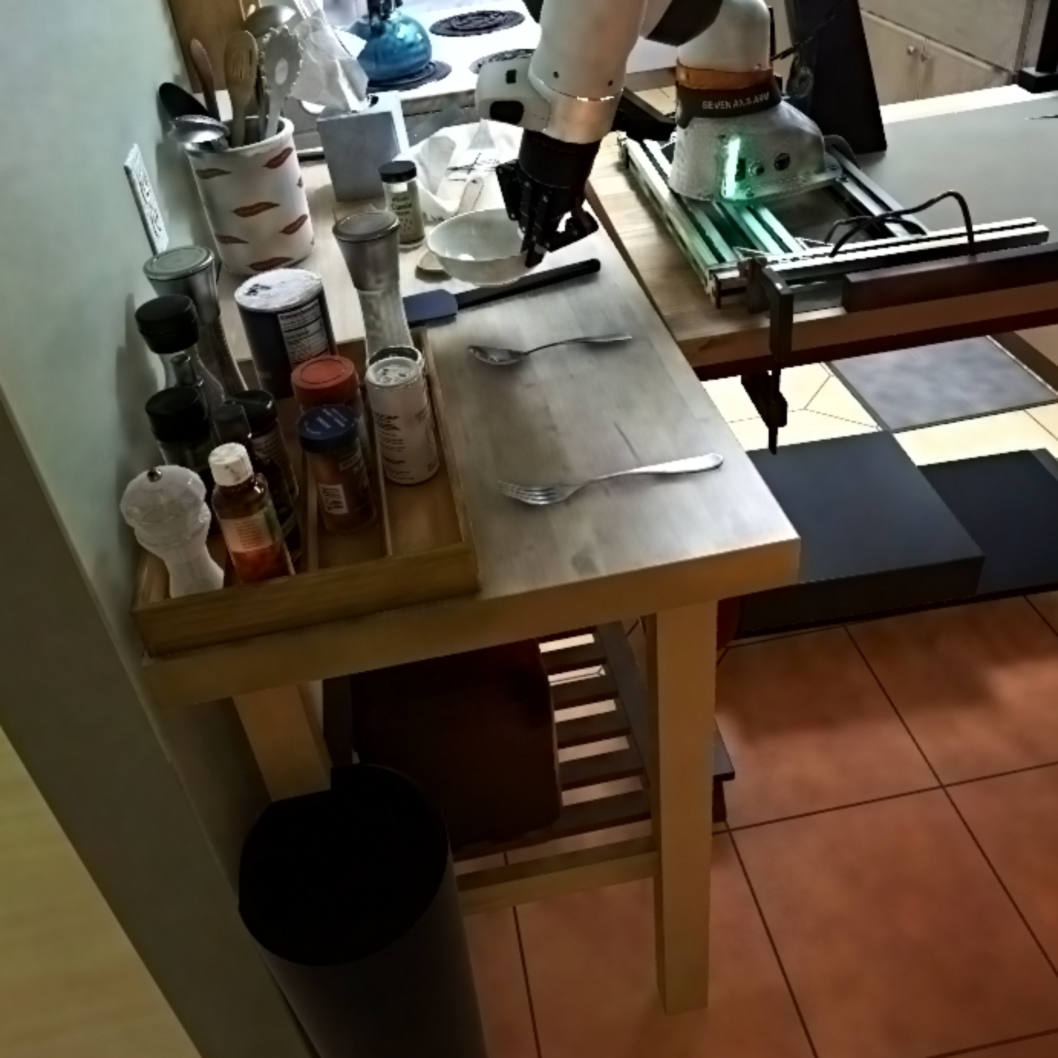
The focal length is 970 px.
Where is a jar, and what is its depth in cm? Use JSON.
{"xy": [333, 487], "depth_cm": 80.7}
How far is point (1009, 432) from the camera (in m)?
2.32
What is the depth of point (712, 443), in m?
0.91
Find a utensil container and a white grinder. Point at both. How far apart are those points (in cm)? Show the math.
Utensil container: pixel (265, 235), depth: about 129.0 cm
White grinder: pixel (163, 504), depth: about 69.4 cm
Difference across the image: about 30.5 cm
Depth difference = 129.0 - 69.4 = 59.6 cm
Distance = sqrt(difference across the image^2 + depth difference^2) = sqrt(30.5^2 + 59.6^2) = 67.0 cm
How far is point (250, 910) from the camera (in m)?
0.90
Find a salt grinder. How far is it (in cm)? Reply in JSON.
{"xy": [382, 308], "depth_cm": 95.0}
